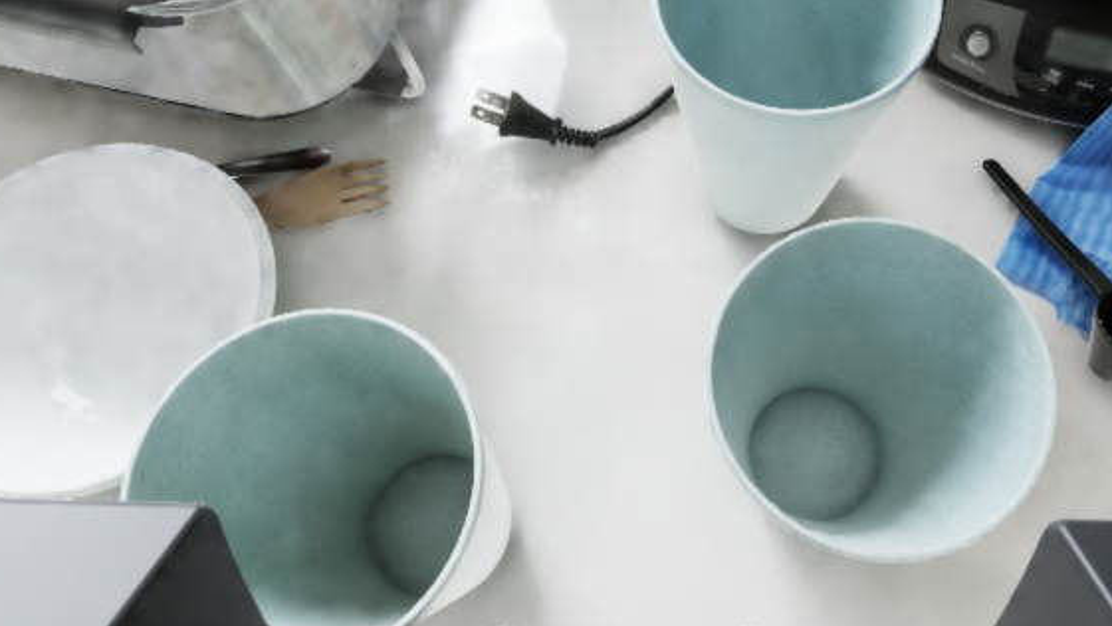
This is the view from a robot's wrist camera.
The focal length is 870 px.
The real width of the pale blue-green cup at (894, 377) is roughly 0.090 metres.
